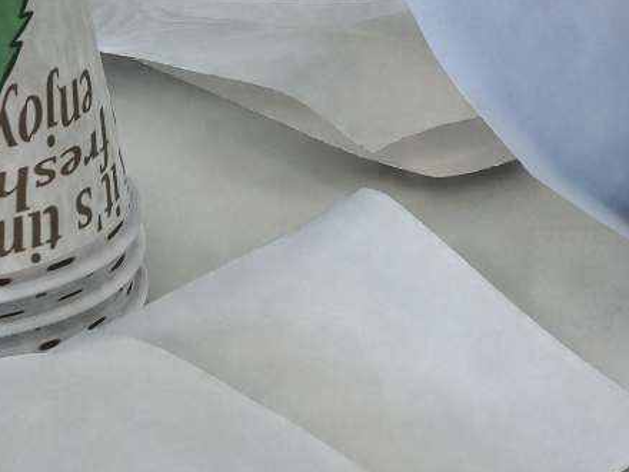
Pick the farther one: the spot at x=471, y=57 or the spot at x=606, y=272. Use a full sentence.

Of the spot at x=471, y=57 and the spot at x=606, y=272, the more remote from the camera is the spot at x=606, y=272.

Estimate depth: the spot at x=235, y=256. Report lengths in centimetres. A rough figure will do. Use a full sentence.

From where the picture was taken, the spot at x=235, y=256 is about 86cm away.

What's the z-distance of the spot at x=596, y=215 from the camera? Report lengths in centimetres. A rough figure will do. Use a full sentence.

In this image, the depth of the spot at x=596, y=215 is roughly 35cm.

